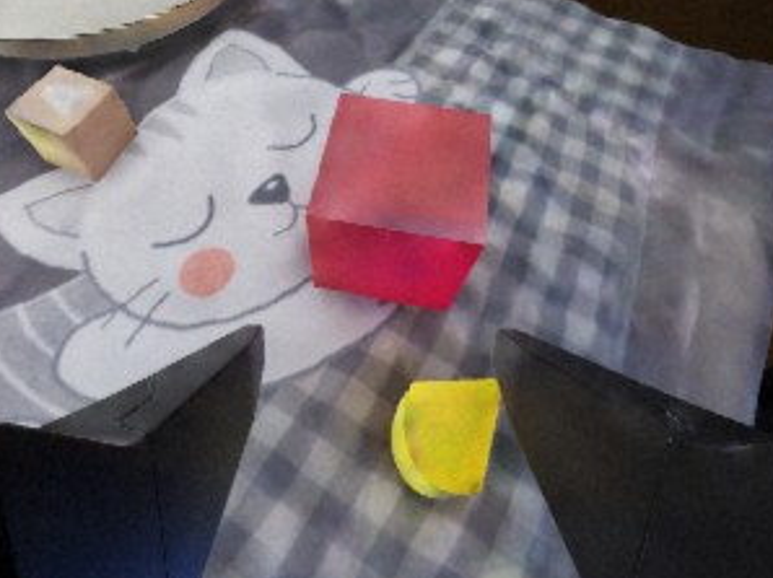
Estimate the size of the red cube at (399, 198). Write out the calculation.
Actual span ≈ 6.7 cm
Opposite edges: (384, 300), (414, 103)
Apparent span = sqrt((414 - 384)^2 + (300 - 103)^2) = 199 px
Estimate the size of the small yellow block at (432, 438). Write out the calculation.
Actual span ≈ 2.7 cm
Opposite edges: (392, 438), (492, 438)
Apparent span = 492 - 392 = 100 px
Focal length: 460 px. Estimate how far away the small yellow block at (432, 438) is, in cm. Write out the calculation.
Distance from the camera = focal length * actual span / apparent span = 460 * 2.7 / 100 = 12.4 cm
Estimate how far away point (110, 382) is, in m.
0.15
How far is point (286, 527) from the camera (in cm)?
13.2
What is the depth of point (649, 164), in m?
0.20
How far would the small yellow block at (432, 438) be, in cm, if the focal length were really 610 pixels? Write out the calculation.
Distance from the camera = focal length * actual span / apparent span = 610 * 2.7 / 100 = 16.5 cm
